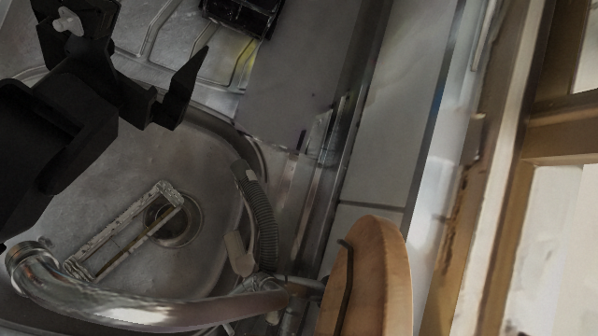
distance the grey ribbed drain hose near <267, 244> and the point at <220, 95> About 23 centimeters apart.
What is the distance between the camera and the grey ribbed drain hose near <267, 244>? I'd say 46 centimeters.
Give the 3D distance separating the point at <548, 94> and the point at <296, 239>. About 36 centimeters, straight-line.
